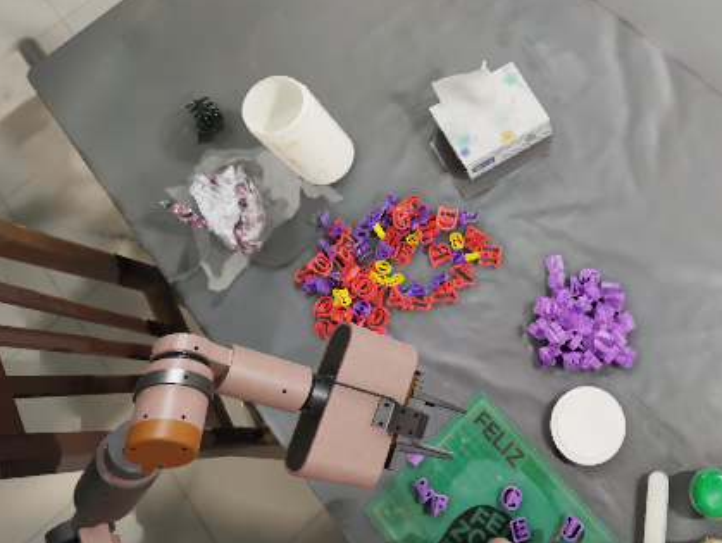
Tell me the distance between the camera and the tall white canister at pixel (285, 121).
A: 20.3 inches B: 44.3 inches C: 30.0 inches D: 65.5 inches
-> B
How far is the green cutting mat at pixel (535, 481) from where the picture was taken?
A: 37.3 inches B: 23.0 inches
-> A
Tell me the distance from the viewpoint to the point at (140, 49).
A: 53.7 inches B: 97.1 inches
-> A
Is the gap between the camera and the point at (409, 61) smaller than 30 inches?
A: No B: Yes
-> A
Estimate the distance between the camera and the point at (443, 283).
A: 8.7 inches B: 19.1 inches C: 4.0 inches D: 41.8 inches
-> D
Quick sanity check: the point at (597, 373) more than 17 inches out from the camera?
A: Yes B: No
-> A
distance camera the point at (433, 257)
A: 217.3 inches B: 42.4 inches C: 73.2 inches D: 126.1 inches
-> B
